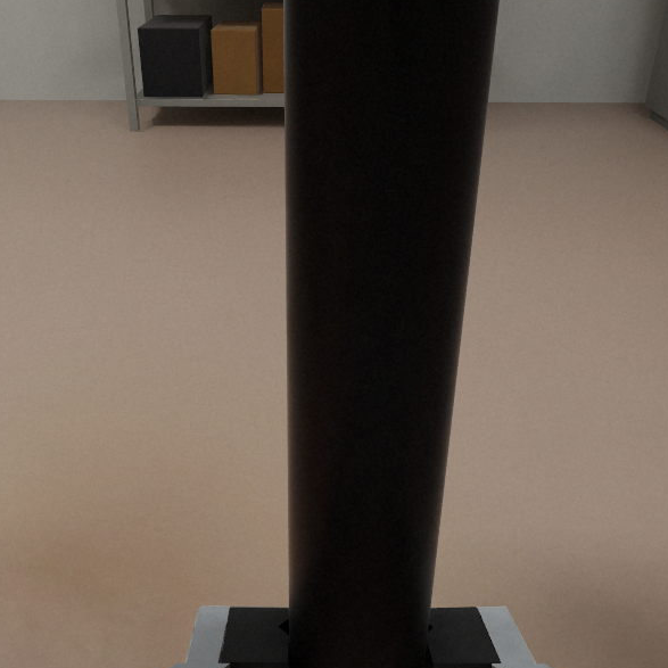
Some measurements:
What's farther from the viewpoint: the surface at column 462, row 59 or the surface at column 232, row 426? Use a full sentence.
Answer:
Of the surface at column 462, row 59 and the surface at column 232, row 426, the one farther from the camera is the surface at column 232, row 426.
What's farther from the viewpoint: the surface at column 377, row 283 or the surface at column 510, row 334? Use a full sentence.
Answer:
Of the surface at column 377, row 283 and the surface at column 510, row 334, the one farther from the camera is the surface at column 510, row 334.
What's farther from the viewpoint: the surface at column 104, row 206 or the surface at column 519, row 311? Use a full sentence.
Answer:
Of the surface at column 104, row 206 and the surface at column 519, row 311, the one farther from the camera is the surface at column 104, row 206.
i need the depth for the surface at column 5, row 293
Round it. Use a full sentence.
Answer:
From the viewpoint of this photo, the surface at column 5, row 293 is 5 feet away.
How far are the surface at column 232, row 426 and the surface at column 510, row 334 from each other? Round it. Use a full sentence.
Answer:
The direct distance between the surface at column 232, row 426 and the surface at column 510, row 334 works out to 2 feet.
